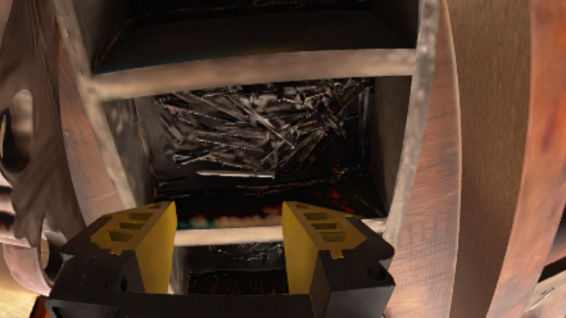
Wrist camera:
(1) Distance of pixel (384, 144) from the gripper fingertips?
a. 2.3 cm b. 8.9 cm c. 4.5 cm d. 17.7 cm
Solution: b
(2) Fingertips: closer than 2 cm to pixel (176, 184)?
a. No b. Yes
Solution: a
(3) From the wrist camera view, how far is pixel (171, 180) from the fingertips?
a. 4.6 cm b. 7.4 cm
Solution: a
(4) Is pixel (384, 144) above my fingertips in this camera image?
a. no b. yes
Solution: b
